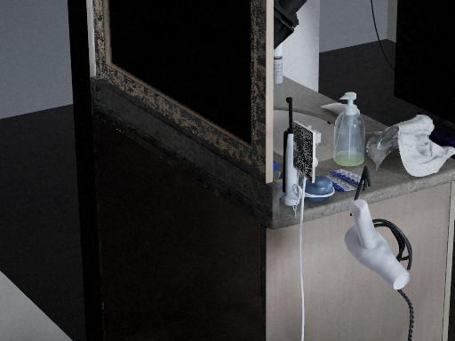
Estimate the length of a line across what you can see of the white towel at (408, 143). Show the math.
Actual size ≈ 13.9 cm
Edges: (401, 122), (419, 176)
Size in pixels = √((419 - 401)² + (176 - 122)²) = 57 px
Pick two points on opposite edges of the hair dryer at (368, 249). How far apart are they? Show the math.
Actual size ≈ 7.5 cm
Edges: (354, 258), (385, 239)
Size in pixels = √((385 - 354)² + (258 - 239)²) = 36 px
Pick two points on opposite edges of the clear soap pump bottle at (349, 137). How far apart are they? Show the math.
Actual size ≈ 18.1 cm
Edges: (348, 166), (351, 92)
Size in pixels = √((351 - 348)² + (166 - 92)²) = 74 px
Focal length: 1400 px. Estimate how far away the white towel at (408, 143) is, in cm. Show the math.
Distance from the camera = focal length × actual size / size in pixels = 1400 × 13.9 / 57 = 341.4 cm
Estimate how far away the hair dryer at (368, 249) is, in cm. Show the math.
Distance from the camera = focal length × actual size / size in pixels = 1400 × 7.5 / 36 = 291.7 cm
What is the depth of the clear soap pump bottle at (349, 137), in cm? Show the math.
Distance from the camera = focal length × actual size / size in pixels = 1400 × 18.1 / 74 = 342.4 cm
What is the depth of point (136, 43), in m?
3.539
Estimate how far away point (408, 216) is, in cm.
338.1
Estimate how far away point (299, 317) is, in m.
3.300
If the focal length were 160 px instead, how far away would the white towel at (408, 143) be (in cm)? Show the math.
Distance from the camera = focal length × actual size / size in pixels = 160 × 13.9 / 57 = 39.0 cm
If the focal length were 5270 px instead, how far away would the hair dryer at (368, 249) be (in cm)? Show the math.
Distance from the camera = focal length × actual size / size in pixels = 5270 × 7.5 / 36 = 1097.9 cm
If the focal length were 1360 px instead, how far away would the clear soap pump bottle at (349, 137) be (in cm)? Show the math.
Distance from the camera = focal length × actual size / size in pixels = 1360 × 18.1 / 74 = 332.6 cm
